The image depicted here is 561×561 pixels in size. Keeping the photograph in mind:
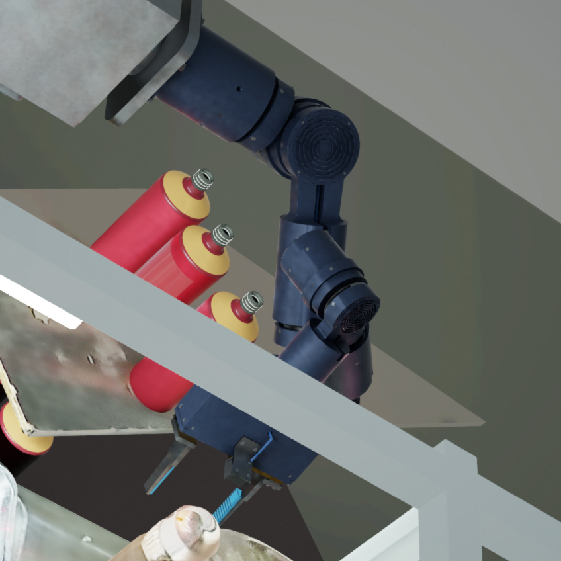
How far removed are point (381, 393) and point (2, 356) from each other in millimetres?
675

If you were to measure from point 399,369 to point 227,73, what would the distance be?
2.475ft

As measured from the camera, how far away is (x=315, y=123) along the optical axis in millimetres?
2501

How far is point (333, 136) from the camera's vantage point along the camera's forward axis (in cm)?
251.7

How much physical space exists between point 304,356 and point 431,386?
81.3 centimetres

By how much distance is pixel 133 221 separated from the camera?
2.686 m

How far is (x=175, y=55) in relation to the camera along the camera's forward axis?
239.2cm

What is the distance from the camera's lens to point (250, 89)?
8.164 ft

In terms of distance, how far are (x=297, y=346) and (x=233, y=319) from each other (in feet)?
0.823

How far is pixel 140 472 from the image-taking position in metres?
2.946

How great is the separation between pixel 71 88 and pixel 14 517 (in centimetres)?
50.3

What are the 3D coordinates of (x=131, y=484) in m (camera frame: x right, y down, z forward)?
(-0.204, 0.280, 2.920)

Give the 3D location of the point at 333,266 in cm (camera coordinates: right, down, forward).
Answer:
(5.7, -1.6, 232.2)

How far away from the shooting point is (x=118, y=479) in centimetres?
290.8

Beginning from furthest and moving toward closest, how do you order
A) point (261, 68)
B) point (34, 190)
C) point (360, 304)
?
1. point (34, 190)
2. point (261, 68)
3. point (360, 304)

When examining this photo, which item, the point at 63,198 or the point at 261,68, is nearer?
the point at 261,68

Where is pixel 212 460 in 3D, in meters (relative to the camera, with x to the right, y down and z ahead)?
(-0.098, 0.259, 3.063)

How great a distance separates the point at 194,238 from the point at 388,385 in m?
0.540

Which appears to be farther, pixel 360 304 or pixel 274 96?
pixel 274 96

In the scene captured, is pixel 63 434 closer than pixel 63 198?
Yes

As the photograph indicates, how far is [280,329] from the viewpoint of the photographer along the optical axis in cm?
254.7

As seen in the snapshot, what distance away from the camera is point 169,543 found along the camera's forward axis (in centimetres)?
236.5

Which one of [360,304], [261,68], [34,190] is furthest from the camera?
[34,190]
